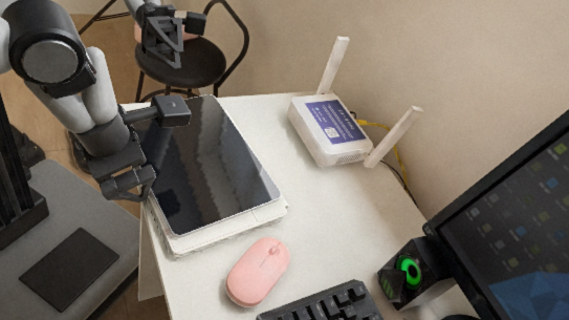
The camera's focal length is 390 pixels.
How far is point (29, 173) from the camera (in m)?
1.184
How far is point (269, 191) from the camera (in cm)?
61.2
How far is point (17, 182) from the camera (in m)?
0.971
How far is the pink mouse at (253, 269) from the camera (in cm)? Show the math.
True size ≈ 5.7 cm
Endpoints: (240, 258), (274, 285)
Apparent size = √((274 - 240)² + (285 - 258)²) = 43 px
Depth = focal length · true size / apparent size = 390 · 5.7 / 43 = 51.7 cm
